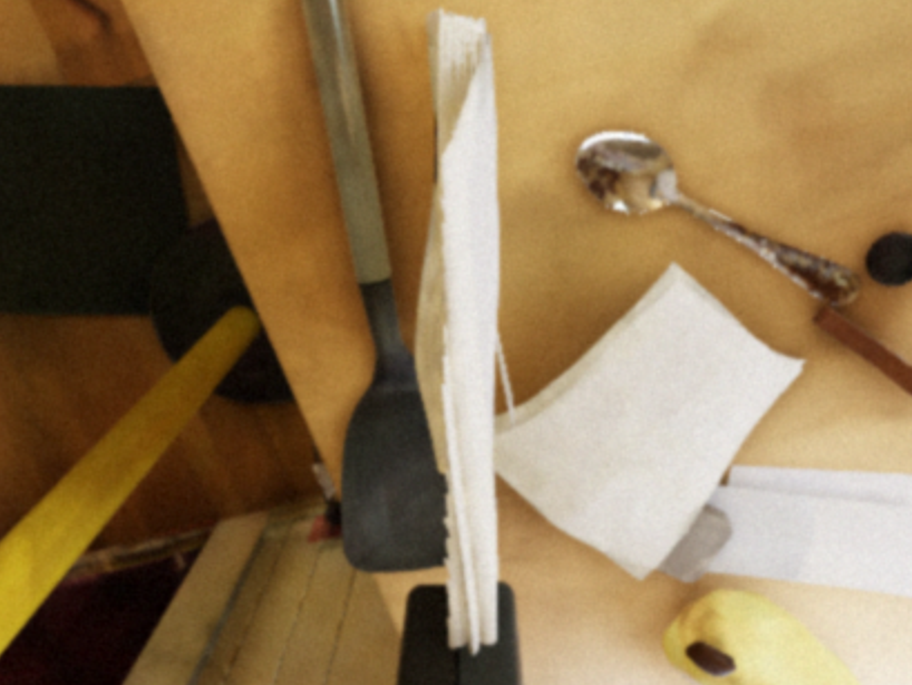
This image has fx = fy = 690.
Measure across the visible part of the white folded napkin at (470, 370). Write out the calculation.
True size ≈ 6.4 cm
Edge pixels: (468, 96), (473, 653)
Size in pixels = sqrt((473 - 468)^2 + (653 - 96)^2) = 557 px
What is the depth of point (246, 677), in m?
0.99
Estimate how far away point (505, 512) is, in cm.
46.2
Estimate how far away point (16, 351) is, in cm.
125.7
